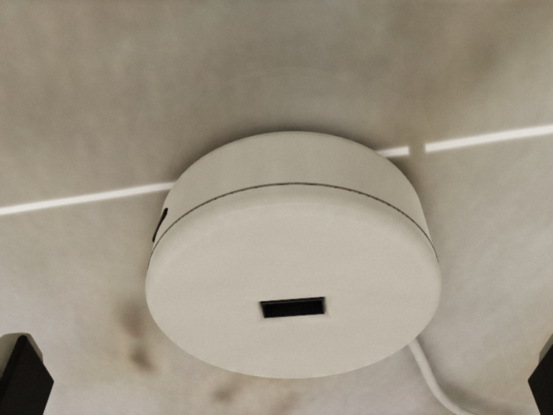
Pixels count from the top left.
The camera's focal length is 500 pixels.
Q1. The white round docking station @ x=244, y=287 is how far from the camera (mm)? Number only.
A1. 97

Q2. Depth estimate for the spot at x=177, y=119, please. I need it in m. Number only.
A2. 0.097

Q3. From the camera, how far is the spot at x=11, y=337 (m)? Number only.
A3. 0.087

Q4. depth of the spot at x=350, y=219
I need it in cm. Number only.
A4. 8.4

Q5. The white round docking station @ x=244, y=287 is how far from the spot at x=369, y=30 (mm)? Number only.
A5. 52

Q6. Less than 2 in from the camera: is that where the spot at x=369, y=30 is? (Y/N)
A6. N

